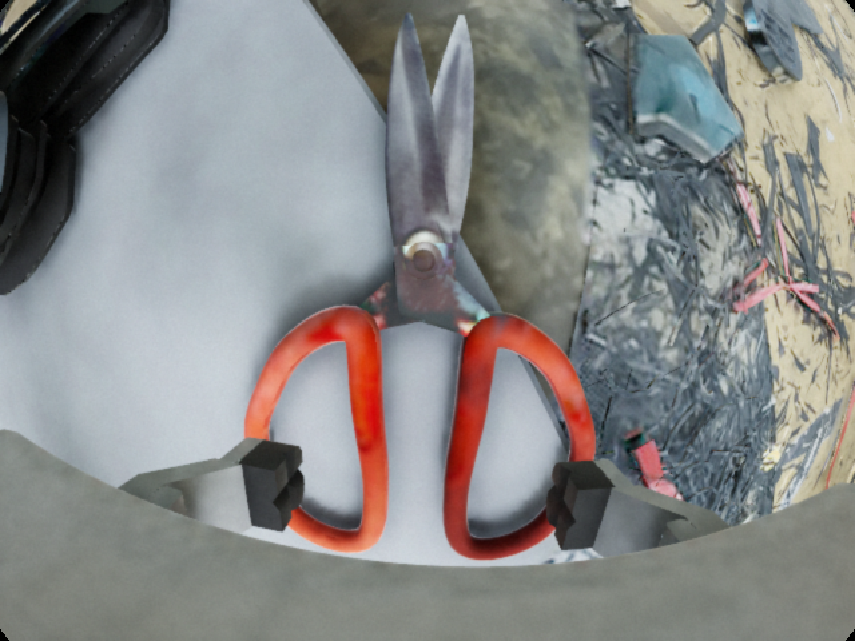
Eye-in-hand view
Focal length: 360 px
Prompt: How far should the hand move laterally to line up with the point at (577, 322)? Roughly is fine.
Response: Roughly 3 inches right for the point at (577, 322).

Prompt: Figure out if the end effector must move up or down in its own image frame to point at the red handled shears at (434, 204).
Response: Up, as the camera sees it.

Prompt: How much must you move, and which ways, to put your fingers on the point at (286, 345)? Roughly is fine.
Response: Travel 2 inches left, 1 inch up and 1 inch forward.

